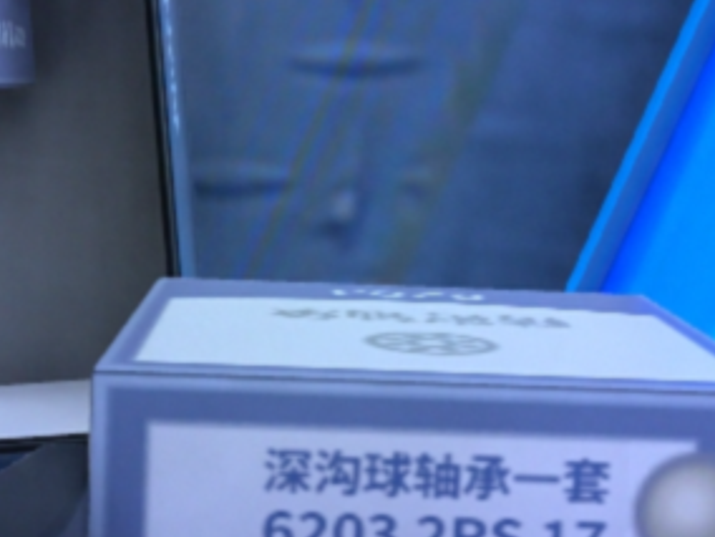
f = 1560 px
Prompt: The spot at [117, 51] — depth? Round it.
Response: 0.27 m

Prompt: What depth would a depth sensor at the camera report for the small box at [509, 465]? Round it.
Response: 0.10 m

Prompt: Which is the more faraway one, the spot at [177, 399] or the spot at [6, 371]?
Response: the spot at [6, 371]

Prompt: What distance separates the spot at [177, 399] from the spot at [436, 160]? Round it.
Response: 0.18 m

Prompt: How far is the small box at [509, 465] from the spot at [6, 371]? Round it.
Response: 0.19 m

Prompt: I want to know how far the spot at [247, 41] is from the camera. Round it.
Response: 0.27 m

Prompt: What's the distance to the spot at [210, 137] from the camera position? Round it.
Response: 0.27 m

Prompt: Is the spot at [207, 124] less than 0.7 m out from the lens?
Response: yep

